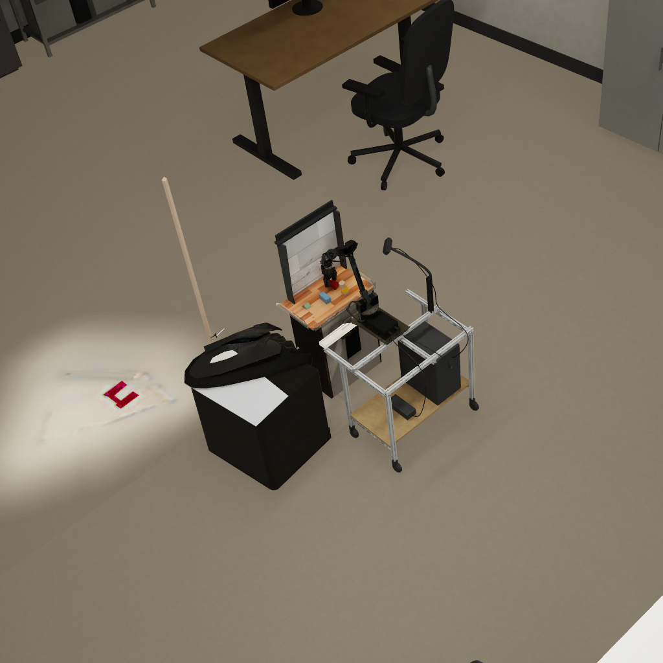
Prompt: What's the depth to the spot at pixel 422,362 in metres? A rough figure will do.
Response: 4.5 m

Prompt: What's the depth to the spot at pixel 311,276 in metres? A rough figure will do.
Response: 4.9 m

Prompt: What's the depth to the spot at pixel 309,216 in metres? A rough figure will do.
Response: 4.7 m

Prompt: What's the depth to the spot at pixel 283,372 in metres? A rough figure will do.
Response: 4.6 m

Prompt: What's the depth to the spot at pixel 382,338 in metres? A rough figure will do.
Response: 4.6 m

Prompt: What's the depth to the spot at pixel 245,406 in metres? A rough figure will do.
Response: 4.5 m

Prompt: What's the distance from my viewpoint to the spot at pixel 253,362 in metres? A rough figure will do.
Response: 4.6 m

Prompt: Give me the direct distance from the spot at pixel 422,362 to the spot at pixel 283,372. Report lengths in metres. A rough figure will do.
Response: 0.6 m

